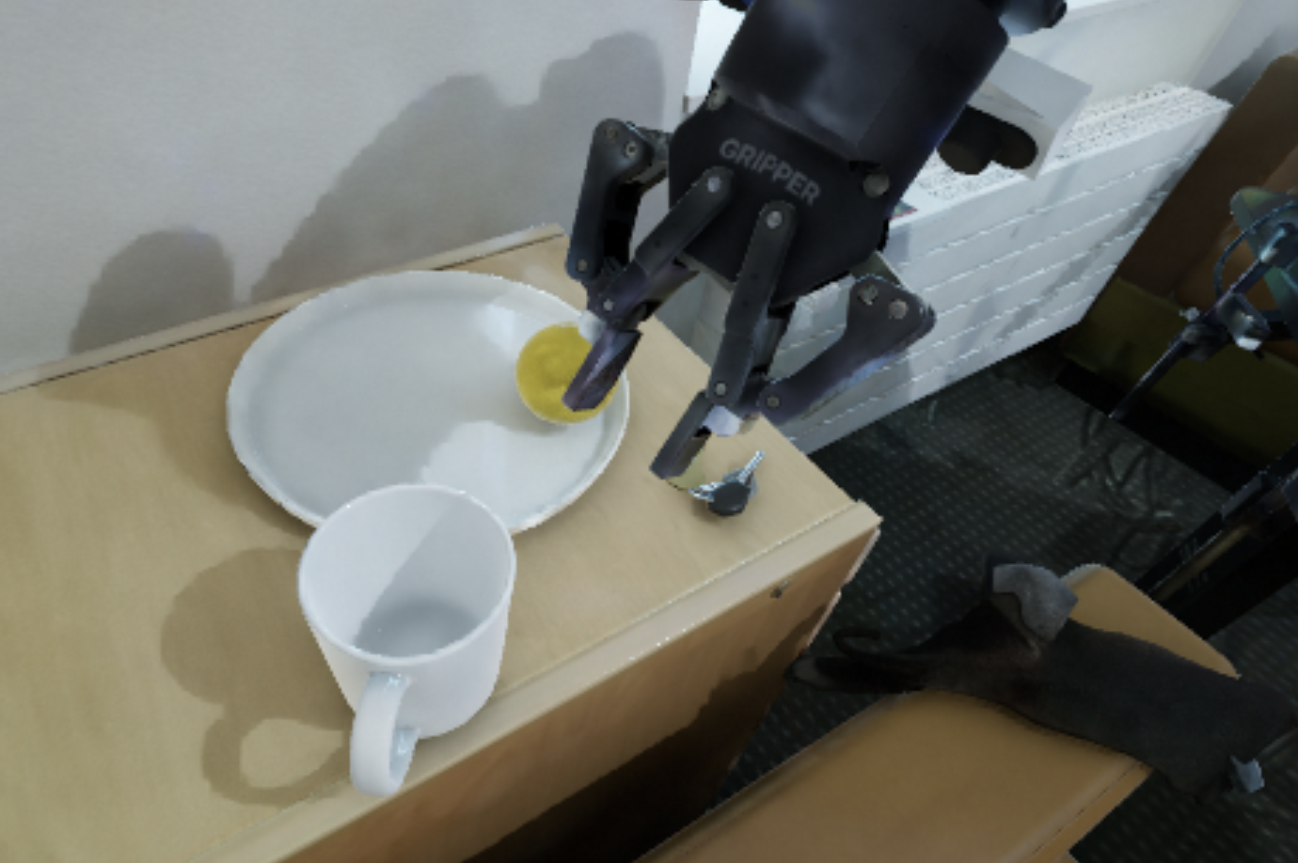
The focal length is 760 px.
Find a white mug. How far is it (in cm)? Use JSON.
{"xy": [427, 619], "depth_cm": 41.0}
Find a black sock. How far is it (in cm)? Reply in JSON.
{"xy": [1211, 717], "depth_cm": 43.1}
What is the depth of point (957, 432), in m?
1.595
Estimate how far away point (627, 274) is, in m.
0.283
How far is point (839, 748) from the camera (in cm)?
42.4
